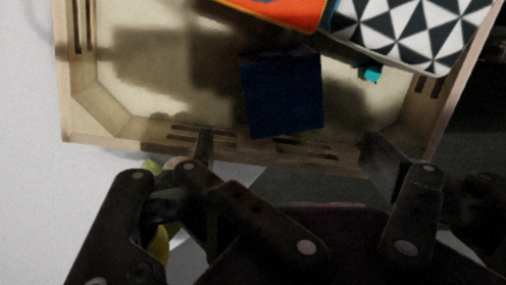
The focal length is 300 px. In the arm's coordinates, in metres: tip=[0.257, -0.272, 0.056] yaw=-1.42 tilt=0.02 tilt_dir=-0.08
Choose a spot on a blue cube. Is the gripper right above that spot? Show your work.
Blue cube: pixel (270, 79)
Where the gripper would land: (273, 111)
Offset right in the image ≈ -0.004 m
Offset up in the image ≈ 0.023 m
Image right, in the arm's axes = (cos(yaw), sin(yaw)) = (cos(-1.42), sin(-1.42)) = (0.150, -0.989)
Image up, in the arm's axes = (-sin(yaw), cos(yaw)) = (0.989, 0.150)
Move = offset right × image right + offset up × image up = -0.004 × (0.150, -0.989) + 0.023 × (0.989, 0.150) = (0.022, 0.007) m
Goal = tip + move = (0.257, -0.272) + (0.022, 0.007) = (0.279, -0.265) m
Distance to move = √(0.022² + 0.007²) = 0.023 m
Lined up (within 0.02 m)? 0.023 ≥ 0.02, so no
